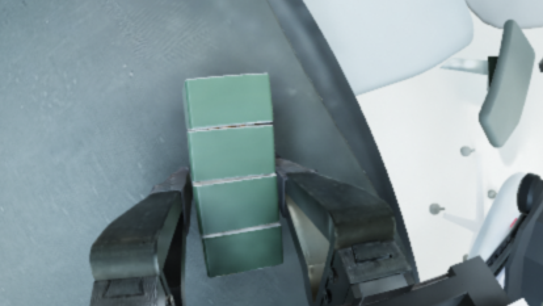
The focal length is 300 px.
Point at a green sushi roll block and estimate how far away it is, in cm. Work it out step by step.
Pixel: (227, 251)
Opposite edges: (203, 256), (281, 244)
Span in pixels = sqrt((281 - 203)^2 + (256 - 244)^2) = 79 px
True span: about 3.6 cm
Depth = focal length * true span / span in pixels = 300 * 3.6 / 79 = 13.7 cm
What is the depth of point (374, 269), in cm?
7.2
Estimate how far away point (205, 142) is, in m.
0.118
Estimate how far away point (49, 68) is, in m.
0.141
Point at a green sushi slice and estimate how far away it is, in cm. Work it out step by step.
Pixel: (222, 216)
Opposite edges: (195, 207), (279, 201)
Span in pixels = sqrt((279 - 195)^2 + (207 - 201)^2) = 84 px
True span: about 3.7 cm
Depth = focal length * true span / span in pixels = 300 * 3.7 / 84 = 13.2 cm
